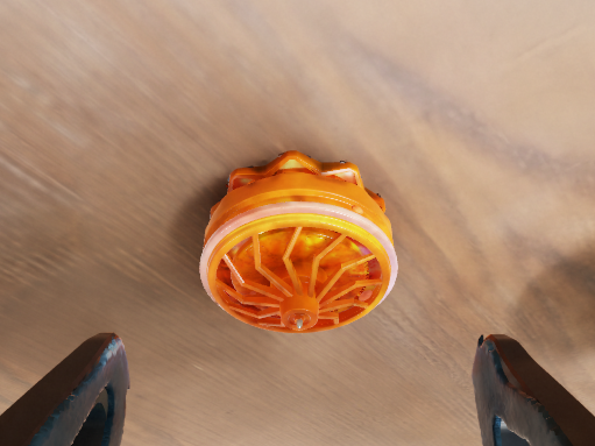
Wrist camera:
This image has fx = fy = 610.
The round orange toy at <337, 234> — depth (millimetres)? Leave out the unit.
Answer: 149
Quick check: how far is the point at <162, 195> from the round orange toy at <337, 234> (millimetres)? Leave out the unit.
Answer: 52
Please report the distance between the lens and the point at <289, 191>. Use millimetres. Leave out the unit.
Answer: 146
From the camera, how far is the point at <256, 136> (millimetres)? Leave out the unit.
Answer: 154
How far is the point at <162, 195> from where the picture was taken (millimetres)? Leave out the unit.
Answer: 169
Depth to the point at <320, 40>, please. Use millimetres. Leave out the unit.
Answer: 134
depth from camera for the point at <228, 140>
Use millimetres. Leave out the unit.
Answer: 155
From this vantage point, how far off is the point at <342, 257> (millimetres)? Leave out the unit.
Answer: 153
